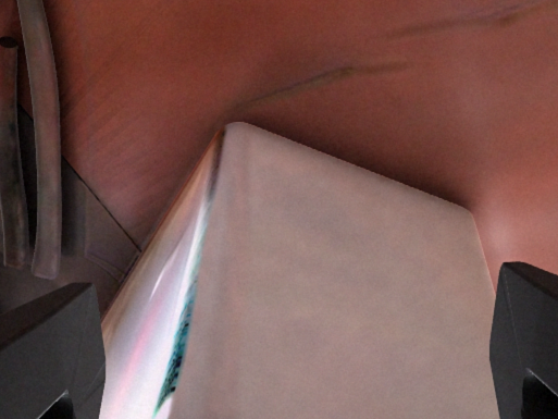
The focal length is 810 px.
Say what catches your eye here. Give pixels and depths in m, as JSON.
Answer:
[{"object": "dark curved strips", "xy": [53, 209], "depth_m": 0.314}]

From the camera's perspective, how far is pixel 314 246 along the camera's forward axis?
0.850ft

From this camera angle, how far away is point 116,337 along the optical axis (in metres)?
0.31

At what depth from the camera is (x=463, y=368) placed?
9.91 inches

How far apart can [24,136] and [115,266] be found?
78 millimetres

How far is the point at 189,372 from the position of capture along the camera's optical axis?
0.689ft

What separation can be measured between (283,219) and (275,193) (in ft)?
0.04

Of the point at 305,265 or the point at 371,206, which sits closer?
the point at 305,265

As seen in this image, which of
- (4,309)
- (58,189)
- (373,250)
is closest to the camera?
(373,250)

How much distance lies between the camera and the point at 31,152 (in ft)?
1.01

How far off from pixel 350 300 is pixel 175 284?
0.05 meters

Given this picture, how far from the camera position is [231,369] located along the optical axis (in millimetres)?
210

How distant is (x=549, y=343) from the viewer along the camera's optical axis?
79 millimetres

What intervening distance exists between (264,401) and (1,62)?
14.3 centimetres

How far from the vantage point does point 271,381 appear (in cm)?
21.3

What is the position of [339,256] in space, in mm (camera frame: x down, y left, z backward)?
(15, -20, -262)

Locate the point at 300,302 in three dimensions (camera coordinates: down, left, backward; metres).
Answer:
(0.027, -0.006, -0.239)

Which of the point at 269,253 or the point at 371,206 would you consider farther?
the point at 371,206
